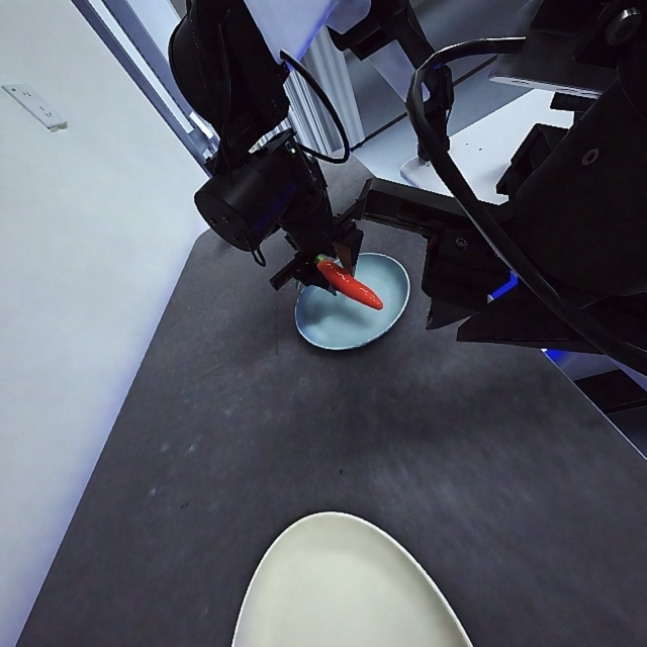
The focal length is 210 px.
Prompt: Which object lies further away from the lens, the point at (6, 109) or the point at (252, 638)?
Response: The point at (6, 109).

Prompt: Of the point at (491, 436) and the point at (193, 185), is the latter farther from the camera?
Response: Yep.

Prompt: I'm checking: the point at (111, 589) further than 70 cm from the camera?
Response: Nope.

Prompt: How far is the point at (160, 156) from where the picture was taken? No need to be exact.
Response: 100 cm.

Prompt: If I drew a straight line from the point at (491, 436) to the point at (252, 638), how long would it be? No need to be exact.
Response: 28 cm.

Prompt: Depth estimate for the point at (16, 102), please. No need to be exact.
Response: 55 cm.

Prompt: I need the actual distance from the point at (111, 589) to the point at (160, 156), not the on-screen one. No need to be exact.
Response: 143 cm.

